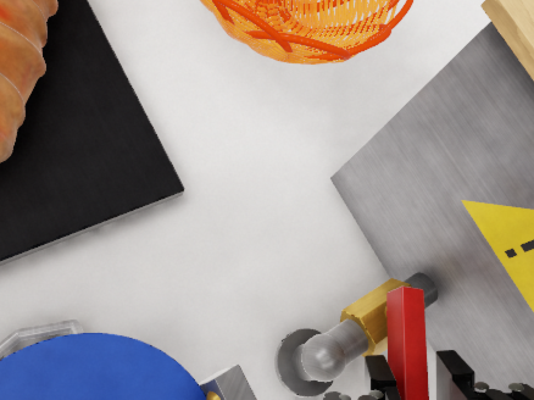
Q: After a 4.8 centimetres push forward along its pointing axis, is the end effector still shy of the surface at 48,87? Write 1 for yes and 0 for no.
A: 0
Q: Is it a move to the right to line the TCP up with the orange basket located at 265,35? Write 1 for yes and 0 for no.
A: 0
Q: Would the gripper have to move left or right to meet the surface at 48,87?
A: left
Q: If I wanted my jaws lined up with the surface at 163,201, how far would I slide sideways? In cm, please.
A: left by 9.4 centimetres
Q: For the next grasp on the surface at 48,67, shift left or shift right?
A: left
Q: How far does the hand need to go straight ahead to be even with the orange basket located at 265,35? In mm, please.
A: approximately 37 millimetres
